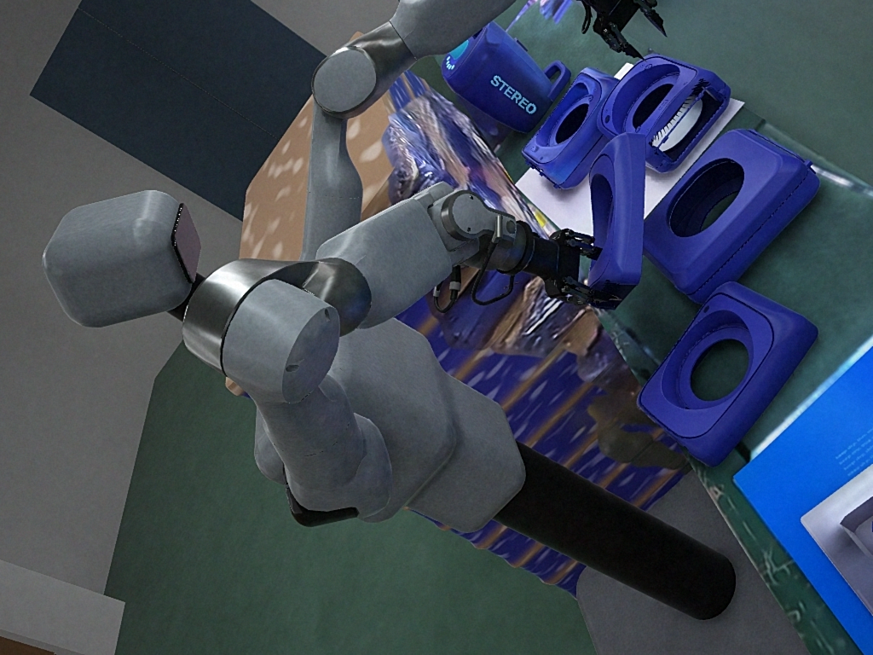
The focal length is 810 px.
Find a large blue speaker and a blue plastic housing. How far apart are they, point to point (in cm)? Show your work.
Large blue speaker: pixel (496, 76), depth ≈ 181.2 cm
Blue plastic housing: pixel (634, 109), depth ≈ 145.5 cm
Difference across the image ≈ 27.8 cm
Depth difference = 181.2 - 145.5 = 35.7 cm
Distance = sqrt(difference across the image^2 + depth difference^2) = sqrt(27.8^2 + 35.7^2) = 45.2 cm
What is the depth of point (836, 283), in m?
0.991
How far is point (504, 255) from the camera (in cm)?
98.9
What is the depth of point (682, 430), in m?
1.011
